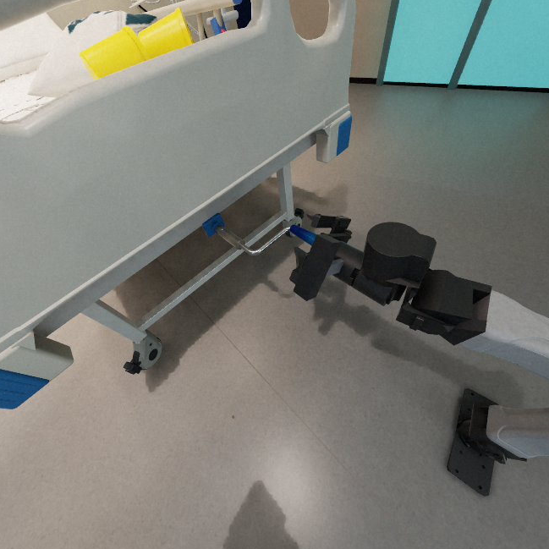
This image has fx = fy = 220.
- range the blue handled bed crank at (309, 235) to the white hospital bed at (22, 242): 43 cm.
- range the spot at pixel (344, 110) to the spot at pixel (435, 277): 52 cm.
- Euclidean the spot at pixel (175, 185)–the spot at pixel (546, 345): 51 cm.
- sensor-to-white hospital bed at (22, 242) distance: 25 cm.
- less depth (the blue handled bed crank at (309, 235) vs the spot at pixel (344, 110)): The blue handled bed crank at (309, 235).
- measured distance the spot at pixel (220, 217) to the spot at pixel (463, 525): 83 cm.
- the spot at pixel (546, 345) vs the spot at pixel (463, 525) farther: The spot at pixel (463, 525).
